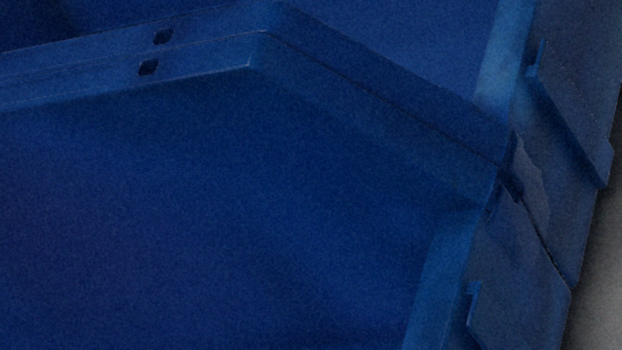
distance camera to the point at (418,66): 625 millimetres
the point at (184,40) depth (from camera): 496 millimetres
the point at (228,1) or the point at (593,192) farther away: the point at (228,1)
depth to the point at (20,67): 526 millimetres
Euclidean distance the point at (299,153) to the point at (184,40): 39 millimetres
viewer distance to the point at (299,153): 496 millimetres
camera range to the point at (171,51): 495 millimetres
